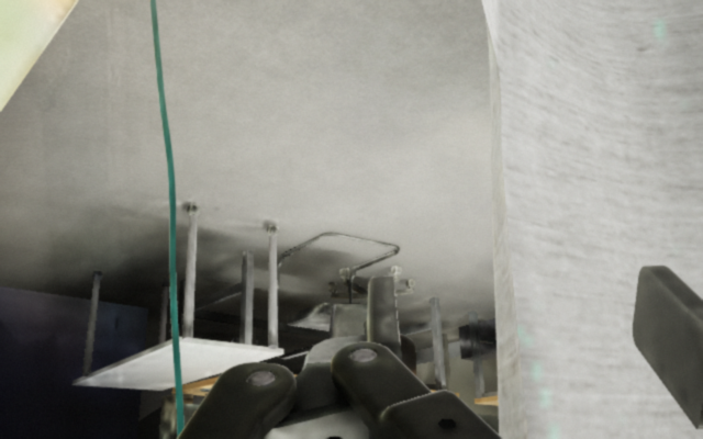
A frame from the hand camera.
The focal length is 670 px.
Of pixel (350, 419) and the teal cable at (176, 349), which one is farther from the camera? teal cable at (176, 349)
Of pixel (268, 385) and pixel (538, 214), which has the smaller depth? pixel (268, 385)
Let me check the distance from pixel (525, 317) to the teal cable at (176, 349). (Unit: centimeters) 46.2
